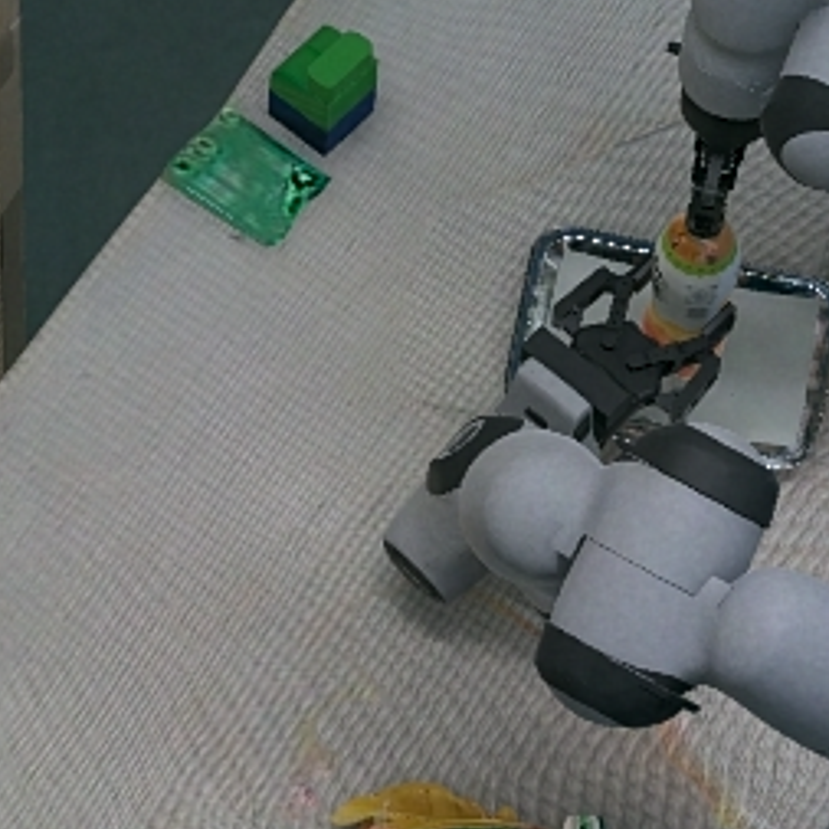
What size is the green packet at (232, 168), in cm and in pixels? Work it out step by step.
Physical size ~ 11.3 cm
Endpoints: (190, 139), (297, 214)
Size in the image = sqrt((297 - 190)**2 + (214 - 139)**2) = 131 px
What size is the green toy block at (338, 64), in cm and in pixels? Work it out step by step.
Physical size ~ 8.5 cm
Endpoints: (293, 107), (366, 39)
Size in the image = sqrt((366 - 293)**2 + (107 - 39)**2) = 100 px
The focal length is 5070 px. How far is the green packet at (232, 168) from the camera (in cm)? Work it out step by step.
Depth = focal length * physical size / size in the image = 5070 * 11.3 / 131 = 437.3 cm
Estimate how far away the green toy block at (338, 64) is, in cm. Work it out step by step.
Depth = focal length * physical size / size in the image = 5070 * 8.5 / 100 = 430.9 cm
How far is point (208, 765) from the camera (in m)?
3.901
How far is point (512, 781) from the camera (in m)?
3.912
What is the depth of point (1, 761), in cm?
389.1
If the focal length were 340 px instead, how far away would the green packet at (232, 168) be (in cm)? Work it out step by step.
Depth = focal length * physical size / size in the image = 340 * 11.3 / 131 = 29.3 cm
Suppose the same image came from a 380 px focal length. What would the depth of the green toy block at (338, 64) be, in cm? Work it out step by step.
Depth = focal length * physical size / size in the image = 380 * 8.5 / 100 = 32.3 cm
